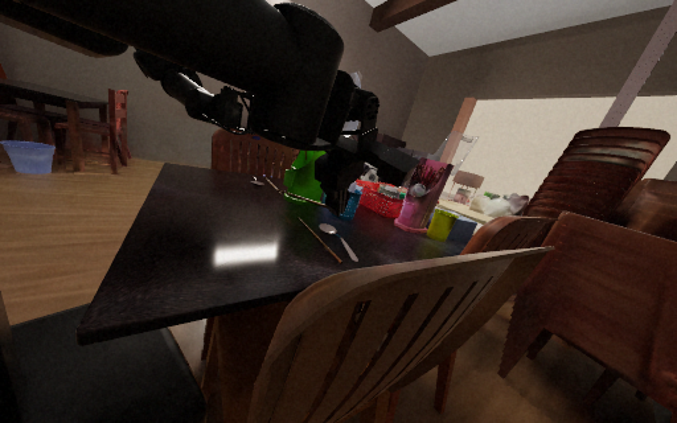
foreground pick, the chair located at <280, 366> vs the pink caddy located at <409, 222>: chair
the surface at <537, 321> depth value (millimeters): 1027
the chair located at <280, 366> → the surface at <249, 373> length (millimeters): 386
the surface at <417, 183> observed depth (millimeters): 786
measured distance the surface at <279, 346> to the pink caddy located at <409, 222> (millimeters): 742
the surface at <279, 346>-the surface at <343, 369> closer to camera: surface at <279, 346>
